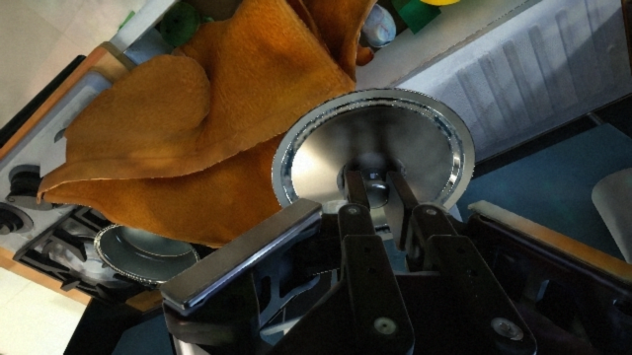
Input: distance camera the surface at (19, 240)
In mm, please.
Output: About 407 mm.
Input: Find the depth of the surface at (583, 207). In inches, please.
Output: About 8.3 in.
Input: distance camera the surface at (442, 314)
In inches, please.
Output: About 3.3 in.
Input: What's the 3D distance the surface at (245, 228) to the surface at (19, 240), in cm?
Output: About 30.0 cm.
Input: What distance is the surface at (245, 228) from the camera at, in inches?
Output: About 12.6 in.
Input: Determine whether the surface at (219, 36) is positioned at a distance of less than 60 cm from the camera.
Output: Yes.
